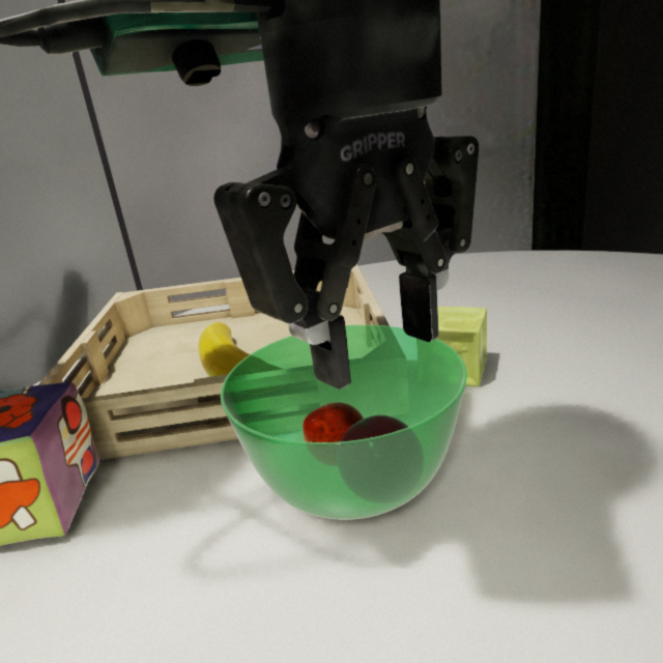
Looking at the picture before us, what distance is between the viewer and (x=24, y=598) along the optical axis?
1.001ft

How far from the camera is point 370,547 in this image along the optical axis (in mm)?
313

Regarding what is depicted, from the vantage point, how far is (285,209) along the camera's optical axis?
210mm

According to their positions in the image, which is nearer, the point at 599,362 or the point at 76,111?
the point at 599,362

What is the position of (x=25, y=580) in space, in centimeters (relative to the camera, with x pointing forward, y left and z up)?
(31.7, 18.2, -14.8)

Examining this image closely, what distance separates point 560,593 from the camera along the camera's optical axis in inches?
10.70

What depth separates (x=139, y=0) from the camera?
0.17 metres

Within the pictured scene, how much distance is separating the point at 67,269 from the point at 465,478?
45.35 inches

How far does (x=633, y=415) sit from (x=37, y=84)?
121.9 cm

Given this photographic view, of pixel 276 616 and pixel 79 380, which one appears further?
pixel 79 380

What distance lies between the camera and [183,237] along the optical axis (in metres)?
1.25

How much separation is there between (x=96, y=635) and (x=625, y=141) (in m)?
1.30

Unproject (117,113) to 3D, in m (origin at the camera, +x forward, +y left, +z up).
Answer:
(1.134, 0.455, 0.463)

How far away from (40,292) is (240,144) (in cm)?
58.2

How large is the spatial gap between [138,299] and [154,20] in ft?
1.51

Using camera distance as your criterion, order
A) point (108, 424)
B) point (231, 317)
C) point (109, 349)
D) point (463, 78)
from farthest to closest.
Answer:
1. point (463, 78)
2. point (231, 317)
3. point (109, 349)
4. point (108, 424)

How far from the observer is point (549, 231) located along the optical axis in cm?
138.9

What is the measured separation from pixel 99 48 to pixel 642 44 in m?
1.18

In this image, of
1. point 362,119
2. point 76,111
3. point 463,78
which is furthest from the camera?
point 463,78

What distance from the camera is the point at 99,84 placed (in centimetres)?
110.9

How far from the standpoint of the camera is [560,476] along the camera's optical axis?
1.152ft

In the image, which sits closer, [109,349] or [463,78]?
[109,349]

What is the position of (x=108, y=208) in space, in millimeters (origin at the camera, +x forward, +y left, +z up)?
(1203, 503, 277)
